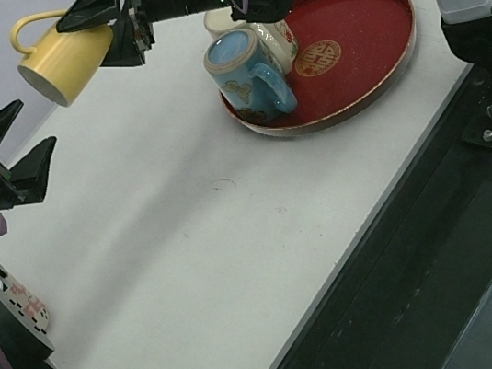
* **estimated depth of the blue mug at (256, 70):** 1.11 m
* **the blue mug at (256, 70) end-to-end length:** 0.14 m
* **grip width for the blue mug at (256, 70):** 0.08 m
